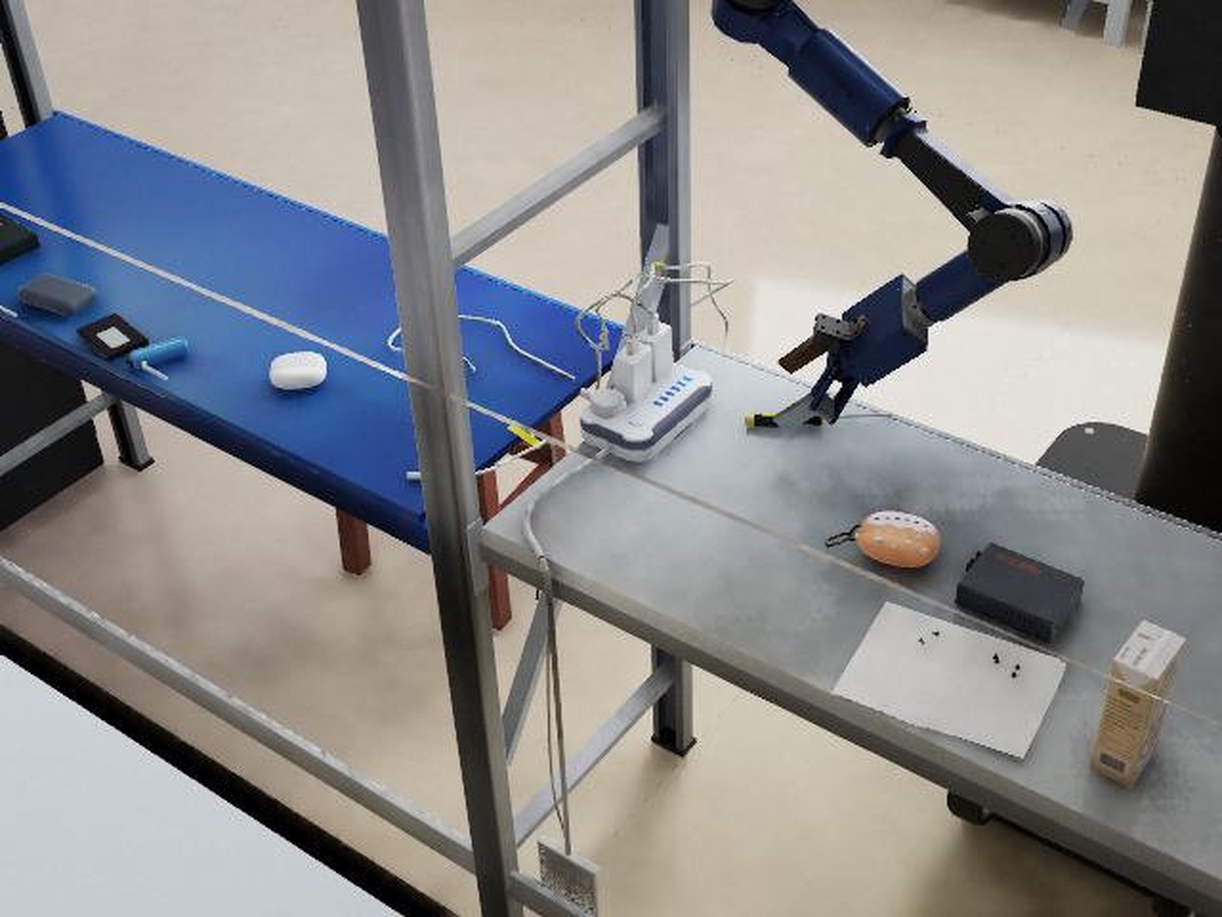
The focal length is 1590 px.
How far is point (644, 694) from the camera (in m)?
2.15
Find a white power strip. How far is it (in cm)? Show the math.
Position in the image: (636, 442)
Edges: (592, 445), (712, 384)
Span in the image = sqrt((712 - 592)^2 + (445 - 384)^2) = 135 px
Physical span: about 15.1 cm
Distance = focal length * physical span / span in the image = 1590 * 15.1 / 135 = 177.8 cm
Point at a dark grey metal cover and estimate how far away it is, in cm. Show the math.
Position in the image: (991, 589)
Edges: (968, 570), (1063, 610)
Span in the image = sqrt((1063 - 968)^2 + (610 - 570)^2) = 103 px
Physical span: about 9.3 cm
Distance = focal length * physical span / span in the image = 1590 * 9.3 / 103 = 143.6 cm
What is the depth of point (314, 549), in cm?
266.3
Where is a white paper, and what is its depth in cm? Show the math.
Position in the image: (963, 661)
Edges: (857, 649), (1045, 711)
Span in the image = sqrt((1045 - 857)^2 + (711 - 649)^2) = 198 px
Physical span: about 17.3 cm
Distance = focal length * physical span / span in the image = 1590 * 17.3 / 198 = 138.9 cm
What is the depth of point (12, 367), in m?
2.62
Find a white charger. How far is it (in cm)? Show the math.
Position in the image: (636, 354)
Edges: (632, 332), (632, 403)
Span in the image = 403 - 332 = 71 px
Physical span: about 7.8 cm
Distance = focal length * physical span / span in the image = 1590 * 7.8 / 71 = 174.7 cm
